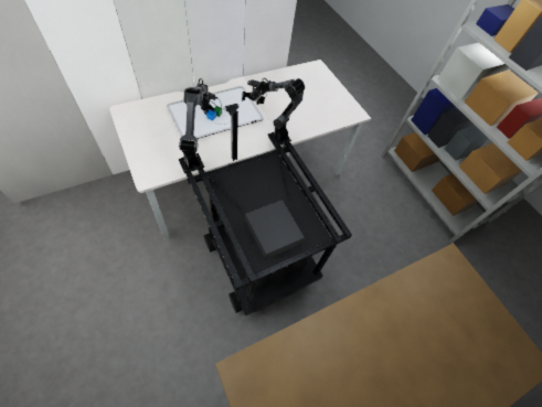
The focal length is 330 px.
Please determine how far apart pixel column 83, row 44 and pixel column 212, row 313 are.
A) 10ft
B) 6ft
C) 16ft
D) 27ft
B) 6ft
How much greater is the camera distance to pixel column 134, row 269 than to pixel column 50, row 39? Measure in feet. Roughly is fine.
2ft.
Is pixel column 434, row 287 less than 10ft from the camera?
A) No
B) Yes
B) Yes
